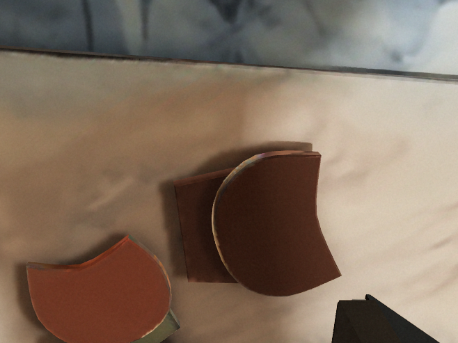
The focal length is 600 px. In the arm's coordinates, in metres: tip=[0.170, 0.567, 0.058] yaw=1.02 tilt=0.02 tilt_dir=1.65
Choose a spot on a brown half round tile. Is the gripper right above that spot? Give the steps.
Brown half round tile: at (245, 209)
Spot straight below the gripper: (143, 182)
Error right in the picture ≈ 0.030 m
Error up in the picture ≈ -0.005 m
Picture right, in the arm's axes = (cos(yaw), sin(yaw)) = (cos(1.02), sin(1.02)) = (0.523, 0.852)
Picture up, in the arm's axes = (-sin(yaw), cos(yaw)) = (-0.852, 0.523)
Move = error right × picture right + error up × picture up = 0.030 × (0.523, 0.852) + (-0.005) × (-0.852, 0.523) = (0.020, 0.023) m
New position = tip + move = (0.170, 0.567) + (0.020, 0.023) = (0.190, 0.590) m
Length of the move = √(0.020² + 0.023²) = 0.030 m
Lined up (within 0.02 m)? 0.030 ≥ 0.02, so no
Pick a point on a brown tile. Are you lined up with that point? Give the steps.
Brown tile: at (203, 244)
Spot straight below the gripper: (143, 182)
Error right in the picture ≈ 0.019 m
Error up in the picture ≈ -0.019 m
Picture right, in the arm's axes = (cos(yaw), sin(yaw)) = (cos(1.02), sin(1.02)) = (0.523, 0.852)
Picture up, in the arm's axes = (-sin(yaw), cos(yaw)) = (-0.852, 0.523)
Move = error right × picture right + error up × picture up = 0.019 × (0.523, 0.852) + (-0.019) × (-0.852, 0.523) = (0.026, 0.006) m
New position = tip + move = (0.170, 0.567) + (0.026, 0.006) = (0.196, 0.573) m
Length of the move = √(0.026² + 0.006²) = 0.027 m
Lined up (within 0.02 m)? 0.027 ≥ 0.02, so no
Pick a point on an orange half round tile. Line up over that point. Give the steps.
Orange half round tile: at (97, 298)
Spot straight below the gripper: (143, 182)
Error right in the picture ≈ -0.015 m
Error up in the picture ≈ -0.037 m
Picture right, in the arm's axes = (cos(yaw), sin(yaw)) = (cos(1.02), sin(1.02)) = (0.523, 0.852)
Picture up, in the arm's axes = (-sin(yaw), cos(yaw)) = (-0.852, 0.523)
Move = error right × picture right + error up × picture up = -0.015 × (0.523, 0.852) + (-0.037) × (-0.852, 0.523) = (0.024, -0.032) m
New position = tip + move = (0.170, 0.567) + (0.024, -0.032) = (0.194, 0.535) m
Length of the move = √(0.024² + (-0.032)²) = 0.040 m
Lined up already (within 0.02 m)? 0.040 ≥ 0.02, so no
